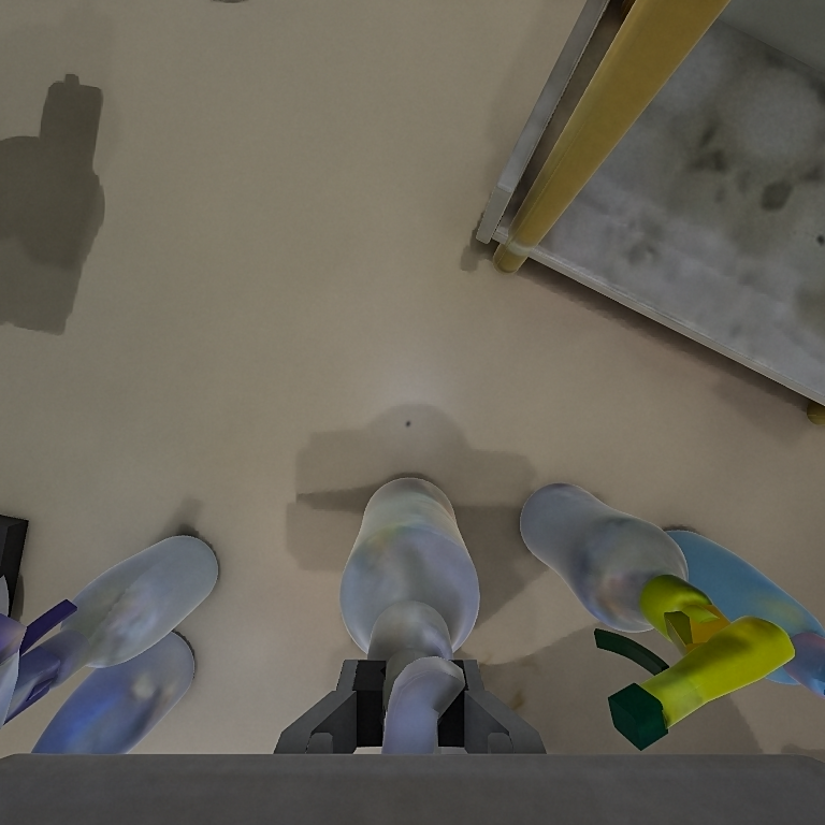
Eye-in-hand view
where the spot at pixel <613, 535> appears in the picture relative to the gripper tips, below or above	Above.
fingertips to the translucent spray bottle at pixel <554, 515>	116 mm right, 8 mm up and 176 mm forward.
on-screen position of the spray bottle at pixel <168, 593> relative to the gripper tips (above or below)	Above.
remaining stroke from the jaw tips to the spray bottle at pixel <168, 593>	155 mm.
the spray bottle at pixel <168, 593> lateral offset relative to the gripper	185 mm left.
